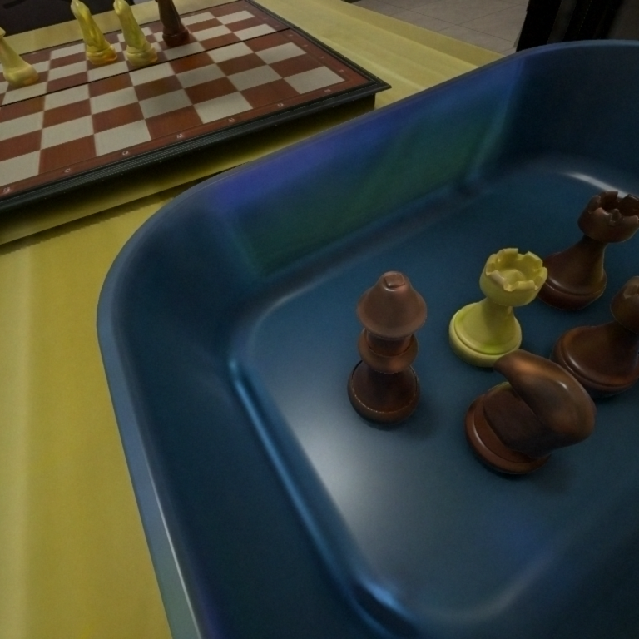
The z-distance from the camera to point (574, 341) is 5 inches.
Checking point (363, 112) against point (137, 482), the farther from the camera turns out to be point (363, 112).
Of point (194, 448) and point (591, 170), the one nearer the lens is point (194, 448).
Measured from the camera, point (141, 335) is 4 inches away.
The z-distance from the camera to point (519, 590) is 4 inches.
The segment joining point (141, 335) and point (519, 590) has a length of 5 inches.
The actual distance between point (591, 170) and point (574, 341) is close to 5 inches.
